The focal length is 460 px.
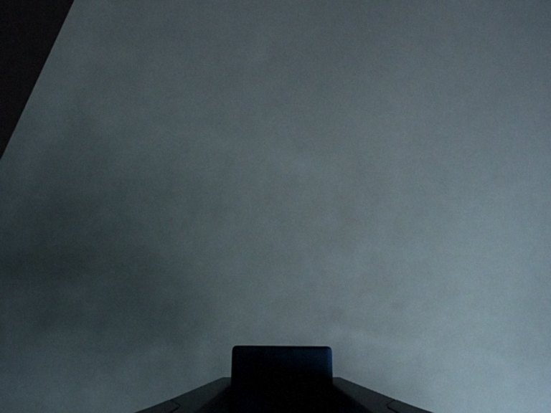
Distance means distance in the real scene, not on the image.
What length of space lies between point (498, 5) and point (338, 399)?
0.778 feet

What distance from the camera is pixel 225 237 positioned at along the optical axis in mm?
212

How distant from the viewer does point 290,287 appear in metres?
0.20

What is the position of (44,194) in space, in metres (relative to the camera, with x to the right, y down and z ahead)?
(-0.109, -0.006, 0.217)

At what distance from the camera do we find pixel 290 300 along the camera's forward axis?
203 millimetres

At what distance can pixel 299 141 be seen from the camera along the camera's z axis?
228 millimetres

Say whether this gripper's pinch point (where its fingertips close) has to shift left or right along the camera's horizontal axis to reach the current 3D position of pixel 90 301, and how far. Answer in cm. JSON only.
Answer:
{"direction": "left", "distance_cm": 8.4}

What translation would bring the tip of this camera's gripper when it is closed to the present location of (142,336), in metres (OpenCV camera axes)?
(-0.060, -0.002, 0.050)

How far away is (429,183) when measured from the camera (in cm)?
22.2

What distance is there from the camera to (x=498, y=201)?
0.721 ft

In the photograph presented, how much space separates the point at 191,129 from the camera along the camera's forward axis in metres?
0.23

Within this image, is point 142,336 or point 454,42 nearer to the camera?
point 142,336

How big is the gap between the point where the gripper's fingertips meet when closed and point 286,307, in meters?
0.06

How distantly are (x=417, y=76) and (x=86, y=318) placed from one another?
199 mm

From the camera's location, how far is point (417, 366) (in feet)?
0.64

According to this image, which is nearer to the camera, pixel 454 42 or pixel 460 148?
pixel 460 148

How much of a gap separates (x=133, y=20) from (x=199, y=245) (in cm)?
13.2

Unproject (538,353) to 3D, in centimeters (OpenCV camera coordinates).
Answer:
(11.2, 6.3, 19.7)

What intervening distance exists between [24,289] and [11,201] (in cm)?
4.3

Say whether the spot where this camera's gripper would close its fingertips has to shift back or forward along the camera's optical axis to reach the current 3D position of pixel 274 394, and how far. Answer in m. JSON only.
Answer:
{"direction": "back", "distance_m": 0.018}

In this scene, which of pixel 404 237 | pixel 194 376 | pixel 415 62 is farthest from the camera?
pixel 415 62

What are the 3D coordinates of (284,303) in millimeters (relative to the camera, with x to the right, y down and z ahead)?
(4, 43, 203)

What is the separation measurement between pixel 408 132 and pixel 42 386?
20.1cm

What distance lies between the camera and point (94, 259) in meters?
0.21

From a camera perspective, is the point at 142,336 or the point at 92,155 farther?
the point at 92,155

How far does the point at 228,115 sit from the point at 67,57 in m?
0.09

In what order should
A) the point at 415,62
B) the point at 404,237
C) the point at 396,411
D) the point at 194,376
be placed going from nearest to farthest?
the point at 396,411 → the point at 194,376 → the point at 404,237 → the point at 415,62
